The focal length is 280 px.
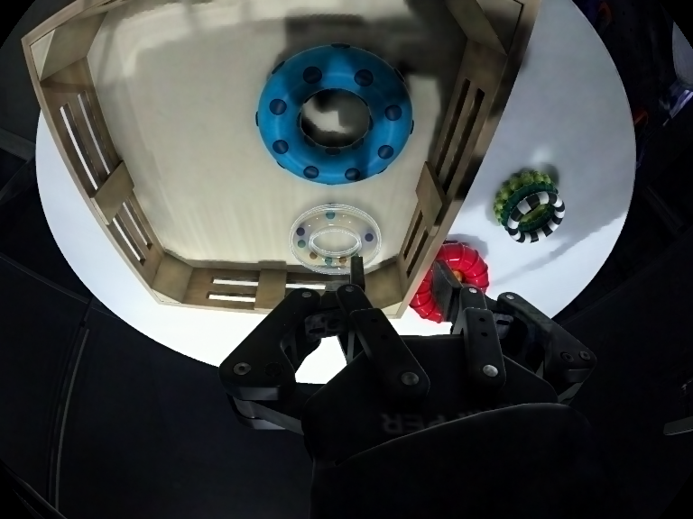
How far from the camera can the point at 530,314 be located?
103 mm

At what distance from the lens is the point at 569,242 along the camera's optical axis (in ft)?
0.914

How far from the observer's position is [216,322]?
42.8cm

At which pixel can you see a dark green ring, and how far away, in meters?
(508, 207), 0.210 meters

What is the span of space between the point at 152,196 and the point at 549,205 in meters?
0.373

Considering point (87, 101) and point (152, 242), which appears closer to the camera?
point (87, 101)

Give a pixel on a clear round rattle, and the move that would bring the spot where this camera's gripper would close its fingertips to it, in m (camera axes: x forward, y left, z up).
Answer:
[354, 218], offset (0.052, 0.025, 0.039)

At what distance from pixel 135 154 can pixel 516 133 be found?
12.19 inches

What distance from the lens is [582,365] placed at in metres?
0.071

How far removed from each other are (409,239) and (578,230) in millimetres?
228

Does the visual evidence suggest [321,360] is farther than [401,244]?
Yes

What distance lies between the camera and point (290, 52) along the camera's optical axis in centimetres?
13.3

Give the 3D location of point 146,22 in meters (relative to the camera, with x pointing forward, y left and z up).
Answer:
(0.097, 0.126, 0.150)

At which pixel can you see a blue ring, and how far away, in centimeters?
[328, 69], 12.2 centimeters

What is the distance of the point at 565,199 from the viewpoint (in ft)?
0.735

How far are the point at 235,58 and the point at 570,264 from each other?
456mm

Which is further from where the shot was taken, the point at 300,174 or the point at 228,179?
the point at 228,179

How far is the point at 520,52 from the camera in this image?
87 mm

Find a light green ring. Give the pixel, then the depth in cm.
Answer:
(538, 178), 19.3 cm

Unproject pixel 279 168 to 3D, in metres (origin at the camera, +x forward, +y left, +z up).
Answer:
(0.203, 0.052, 0.070)

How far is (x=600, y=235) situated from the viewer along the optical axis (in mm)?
266
